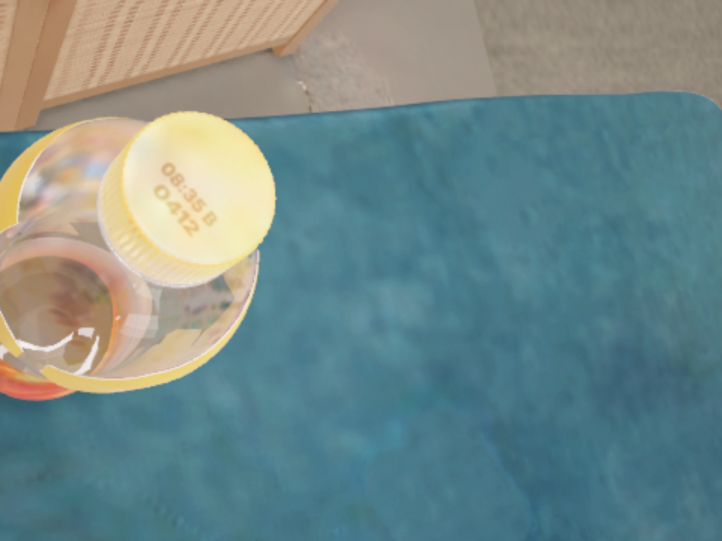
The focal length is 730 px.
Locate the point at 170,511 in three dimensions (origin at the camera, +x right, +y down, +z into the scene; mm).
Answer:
(-86, 109, 329)

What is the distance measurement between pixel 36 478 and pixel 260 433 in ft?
0.340

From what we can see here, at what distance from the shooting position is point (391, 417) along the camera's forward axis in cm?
39.8

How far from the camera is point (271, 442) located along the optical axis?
1.181 feet

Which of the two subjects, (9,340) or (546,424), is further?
(546,424)

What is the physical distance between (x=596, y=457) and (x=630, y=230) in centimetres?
16.3

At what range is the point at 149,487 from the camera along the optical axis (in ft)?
1.069

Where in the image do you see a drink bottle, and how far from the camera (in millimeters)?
(127, 322), 153 millimeters

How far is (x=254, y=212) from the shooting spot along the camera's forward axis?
13.7 centimetres

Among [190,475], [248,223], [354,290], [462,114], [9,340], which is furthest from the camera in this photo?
[462,114]

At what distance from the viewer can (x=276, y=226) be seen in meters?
0.384

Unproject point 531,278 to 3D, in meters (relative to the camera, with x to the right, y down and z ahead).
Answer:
(0.108, 0.005, 0.471)

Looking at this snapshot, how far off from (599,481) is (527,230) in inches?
6.45

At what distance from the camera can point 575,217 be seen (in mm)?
502

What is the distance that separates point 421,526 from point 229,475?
0.114m

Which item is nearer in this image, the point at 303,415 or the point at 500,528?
the point at 303,415

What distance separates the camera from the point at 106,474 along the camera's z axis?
0.317 metres

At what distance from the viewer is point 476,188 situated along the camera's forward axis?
46.1cm
